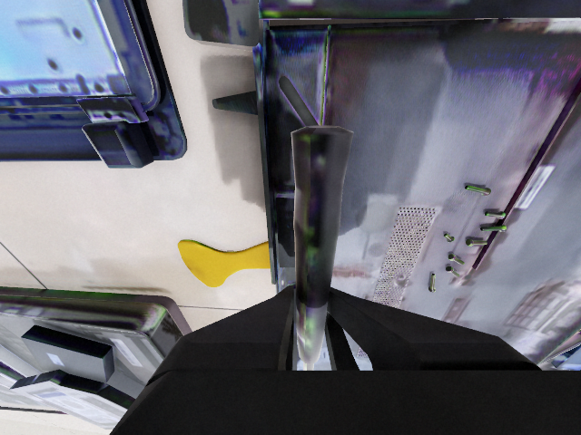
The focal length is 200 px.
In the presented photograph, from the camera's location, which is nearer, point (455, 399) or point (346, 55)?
point (455, 399)

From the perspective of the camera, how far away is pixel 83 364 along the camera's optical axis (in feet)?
0.653

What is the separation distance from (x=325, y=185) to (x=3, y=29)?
0.473ft

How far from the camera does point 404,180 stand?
0.108 m

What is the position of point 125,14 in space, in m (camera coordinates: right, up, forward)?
(-0.063, 0.078, 0.078)

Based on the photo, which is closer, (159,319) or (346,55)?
(346,55)

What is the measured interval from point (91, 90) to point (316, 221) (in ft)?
0.386

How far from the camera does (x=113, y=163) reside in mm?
98

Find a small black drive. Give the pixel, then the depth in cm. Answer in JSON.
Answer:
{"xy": [53, 343], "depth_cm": 18.2}

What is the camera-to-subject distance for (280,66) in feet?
0.284

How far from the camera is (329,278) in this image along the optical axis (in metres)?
0.082

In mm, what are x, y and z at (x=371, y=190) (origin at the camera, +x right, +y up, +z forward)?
(45, 15, 112)

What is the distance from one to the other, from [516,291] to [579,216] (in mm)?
61

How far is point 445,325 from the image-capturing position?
1.68 inches

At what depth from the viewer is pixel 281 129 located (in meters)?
0.099

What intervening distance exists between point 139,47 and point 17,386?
390mm

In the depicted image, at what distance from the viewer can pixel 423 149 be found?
10.0cm

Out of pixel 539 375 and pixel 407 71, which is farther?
pixel 407 71
